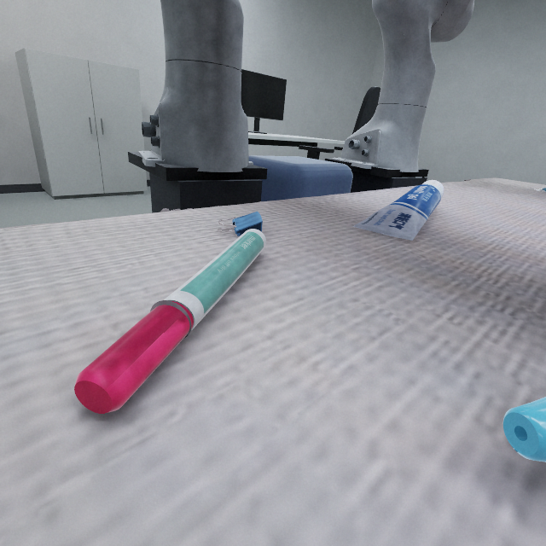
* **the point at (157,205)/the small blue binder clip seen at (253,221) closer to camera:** small blue binder clip seen at (253,221)
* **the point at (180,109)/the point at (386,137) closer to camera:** point at (180,109)
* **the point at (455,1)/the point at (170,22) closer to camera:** point at (170,22)
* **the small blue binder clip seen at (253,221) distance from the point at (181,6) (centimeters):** 35
